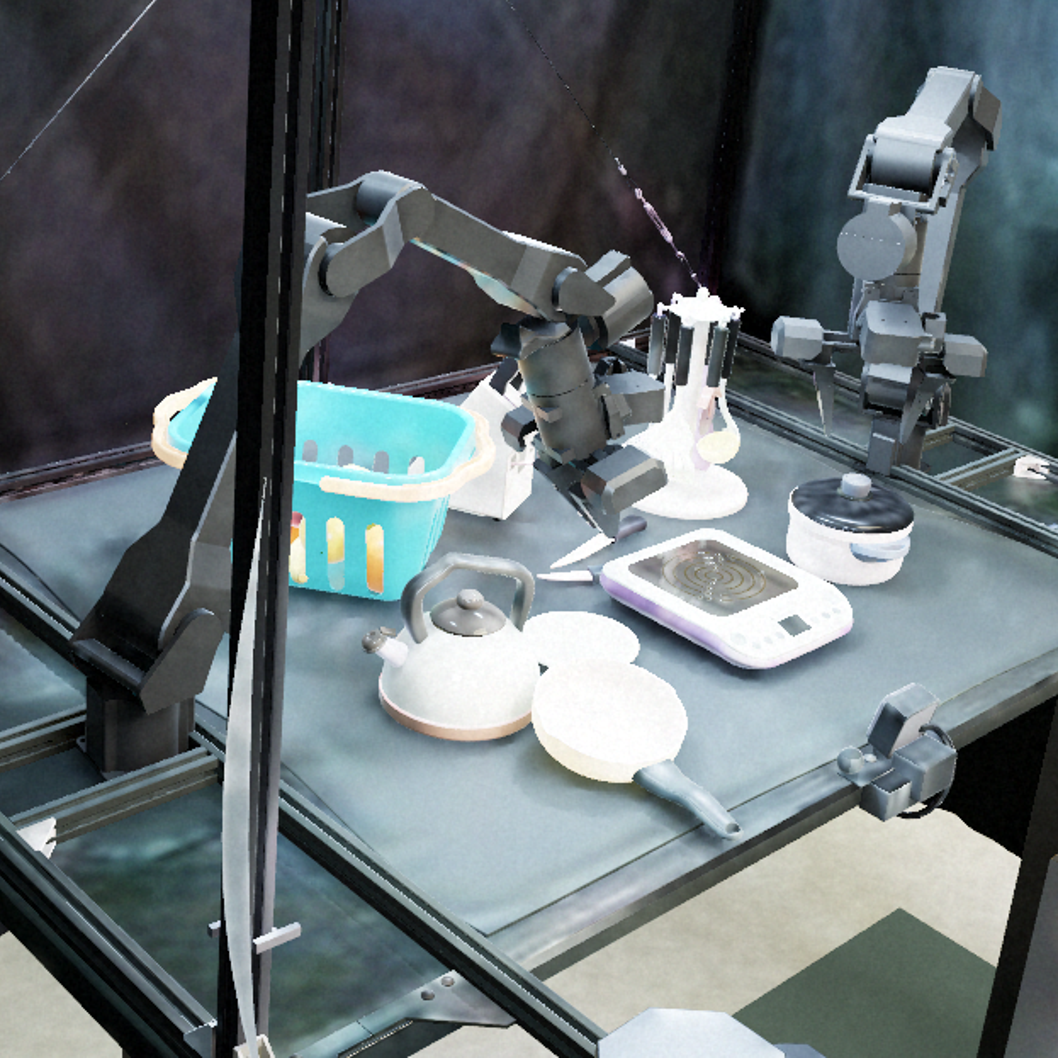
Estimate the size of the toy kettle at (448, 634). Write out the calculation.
Actual size ~ 13.5 cm
Opposite edges: (444, 555), (455, 740)
Apparent size = sqrt((455 - 444)**2 + (740 - 555)**2) = 185 px
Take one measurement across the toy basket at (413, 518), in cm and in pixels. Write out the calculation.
Actual size ~ 18.5 cm
Opposite edges: (370, 597), (400, 395)
Apparent size = sqrt((400 - 370)**2 + (597 - 395)**2) = 204 px
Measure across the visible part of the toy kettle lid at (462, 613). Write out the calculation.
Actual size ~ 5.6 cm
Opposite edges: (430, 613), (504, 613)
Apparent size = 504 - 430 = 74 px
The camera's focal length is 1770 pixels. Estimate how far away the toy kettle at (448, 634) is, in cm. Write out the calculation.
Distance from the camera = focal length * actual size / apparent size = 1770 * 13.5 / 185 = 129.2 cm
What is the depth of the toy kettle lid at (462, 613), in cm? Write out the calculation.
Distance from the camera = focal length * actual size / apparent size = 1770 * 5.6 / 74 = 133.9 cm
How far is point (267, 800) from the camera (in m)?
0.88
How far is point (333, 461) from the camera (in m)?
1.58
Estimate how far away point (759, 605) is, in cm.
148.2
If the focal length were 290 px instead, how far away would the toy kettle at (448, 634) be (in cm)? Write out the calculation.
Distance from the camera = focal length * actual size / apparent size = 290 * 13.5 / 185 = 21.2 cm
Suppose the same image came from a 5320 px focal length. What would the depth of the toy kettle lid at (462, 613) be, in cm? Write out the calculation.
Distance from the camera = focal length * actual size / apparent size = 5320 * 5.6 / 74 = 402.6 cm
